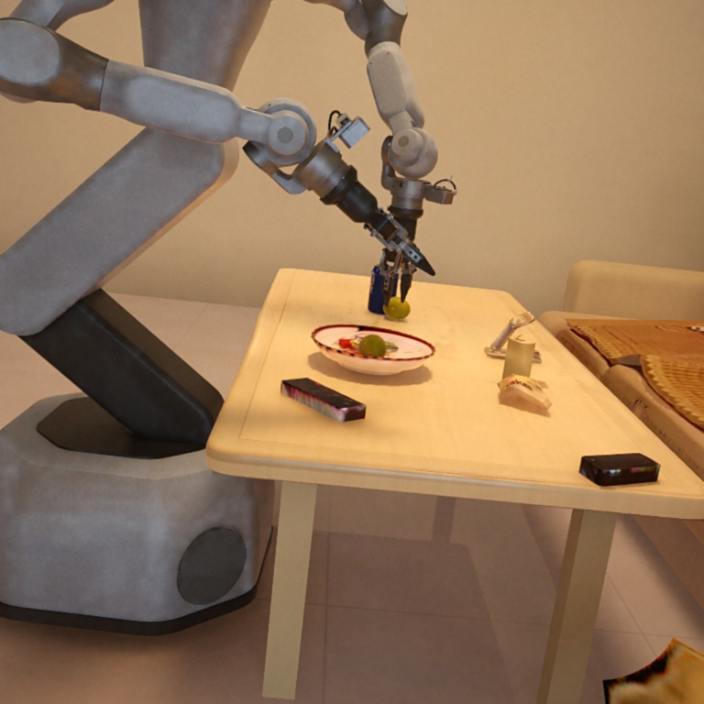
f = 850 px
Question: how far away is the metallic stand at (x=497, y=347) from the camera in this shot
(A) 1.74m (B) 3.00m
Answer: A

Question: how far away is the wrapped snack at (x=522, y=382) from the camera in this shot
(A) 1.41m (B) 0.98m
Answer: A

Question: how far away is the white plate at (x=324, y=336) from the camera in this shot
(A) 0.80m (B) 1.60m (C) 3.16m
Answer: B

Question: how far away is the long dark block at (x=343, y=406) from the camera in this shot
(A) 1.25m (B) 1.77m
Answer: A

